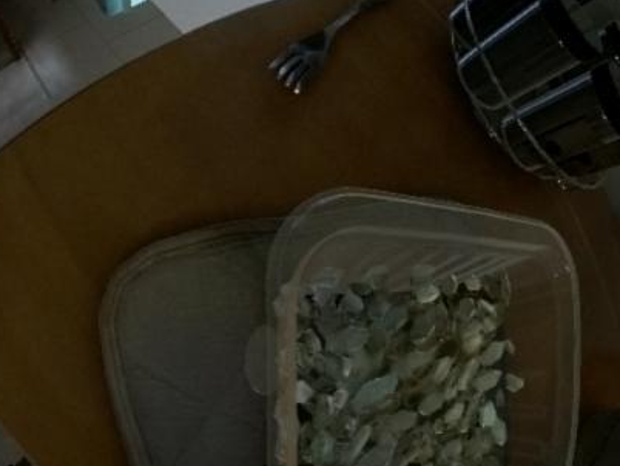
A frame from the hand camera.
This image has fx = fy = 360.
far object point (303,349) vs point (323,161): Point (323,161)
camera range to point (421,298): 13.9 cm
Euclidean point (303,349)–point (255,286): 3.9 cm
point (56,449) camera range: 11.0 cm
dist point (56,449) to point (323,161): 19.0 cm
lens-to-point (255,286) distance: 14.8 cm
